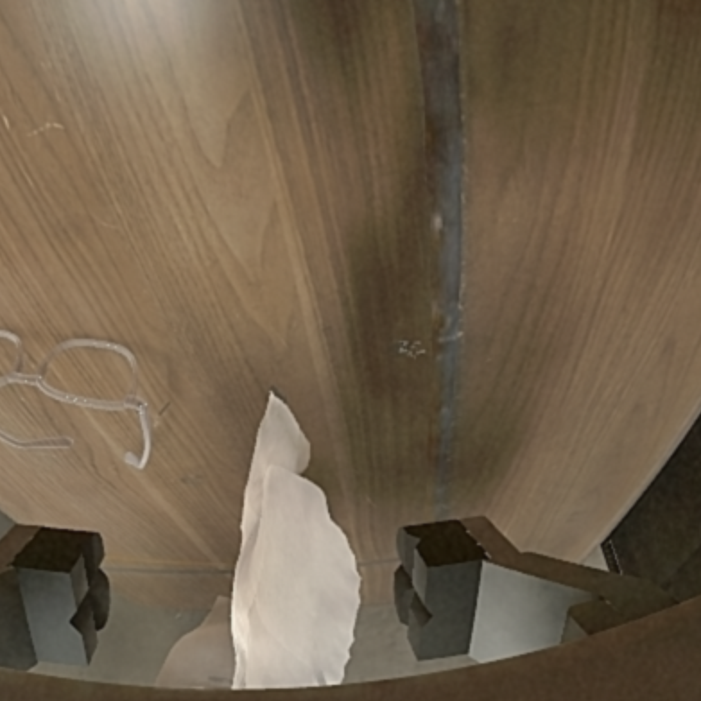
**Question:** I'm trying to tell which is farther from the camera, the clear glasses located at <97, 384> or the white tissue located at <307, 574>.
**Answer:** clear glasses

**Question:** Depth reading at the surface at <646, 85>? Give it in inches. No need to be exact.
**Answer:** 8

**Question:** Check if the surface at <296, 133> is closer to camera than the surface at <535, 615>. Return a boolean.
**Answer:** false

